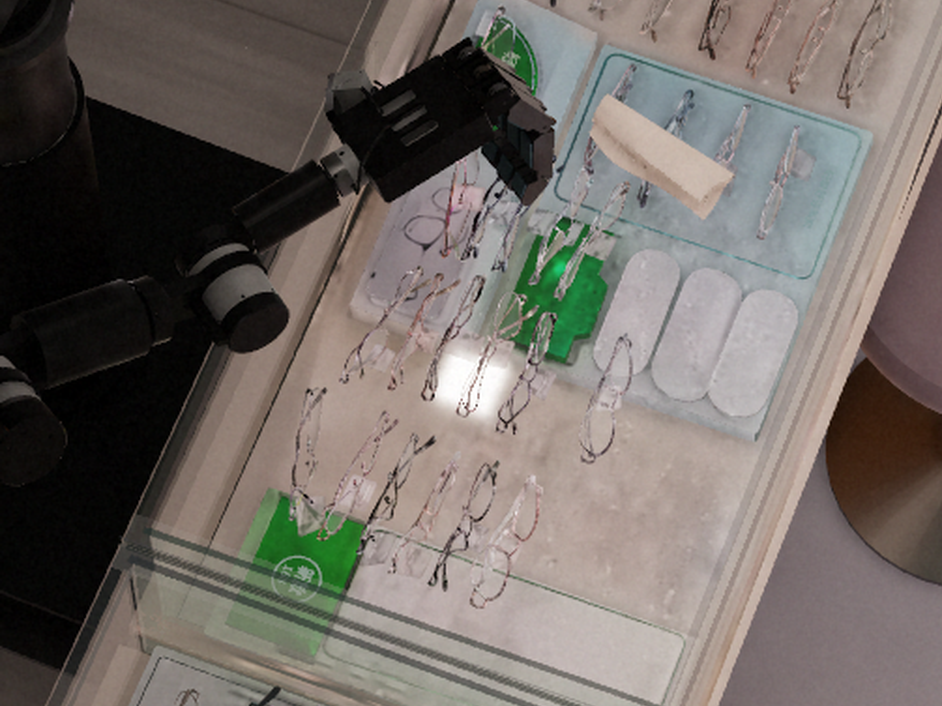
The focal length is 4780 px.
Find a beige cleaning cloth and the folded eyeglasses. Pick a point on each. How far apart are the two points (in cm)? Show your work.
Beige cleaning cloth: at (691, 186), depth ≈ 459.0 cm
Folded eyeglasses: at (508, 317), depth ≈ 450.5 cm
Offset across the image ≈ 21.5 cm
Depth offset = 459.0 − 450.5 = 8.5 cm
Straight-line distance = √(offset across the image² + depth offset²) = √(21.5² + 8.5²) = 23.1 cm
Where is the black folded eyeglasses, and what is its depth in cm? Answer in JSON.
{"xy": [377, 553], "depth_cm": 442.8}
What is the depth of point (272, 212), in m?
4.392
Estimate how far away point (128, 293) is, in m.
4.316
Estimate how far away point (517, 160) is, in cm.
452.0
